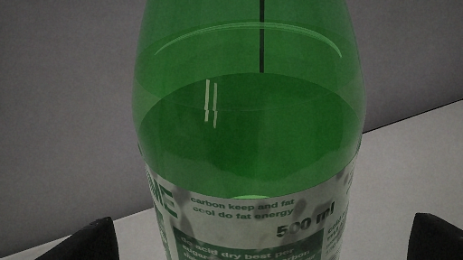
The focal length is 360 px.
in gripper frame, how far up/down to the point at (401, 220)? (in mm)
76 millimetres down
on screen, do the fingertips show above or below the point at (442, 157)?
below
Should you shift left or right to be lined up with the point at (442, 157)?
right
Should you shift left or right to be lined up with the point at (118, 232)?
left
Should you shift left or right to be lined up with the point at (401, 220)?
right
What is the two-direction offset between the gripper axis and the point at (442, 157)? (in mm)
175 millimetres right, 52 millimetres down
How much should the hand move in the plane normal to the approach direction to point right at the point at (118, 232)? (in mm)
101 millimetres left, 87 millimetres down
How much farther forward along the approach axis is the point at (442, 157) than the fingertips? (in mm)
205 millimetres
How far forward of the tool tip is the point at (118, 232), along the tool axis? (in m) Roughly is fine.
0.13 metres
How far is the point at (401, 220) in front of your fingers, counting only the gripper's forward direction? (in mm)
135 millimetres
